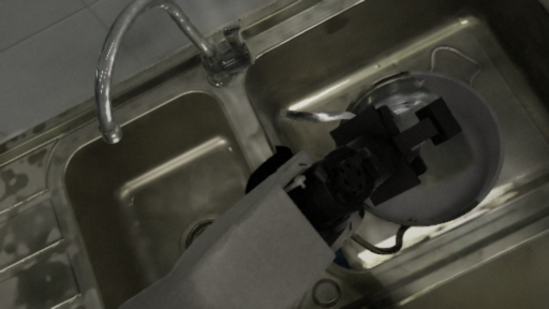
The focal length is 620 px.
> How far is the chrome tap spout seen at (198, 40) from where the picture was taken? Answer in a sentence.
It's roughly 87.3 cm from the lens.
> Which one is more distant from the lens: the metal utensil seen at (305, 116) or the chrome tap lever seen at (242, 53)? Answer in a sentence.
The chrome tap lever is more distant.
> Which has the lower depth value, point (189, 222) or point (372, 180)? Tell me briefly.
Going with point (372, 180).
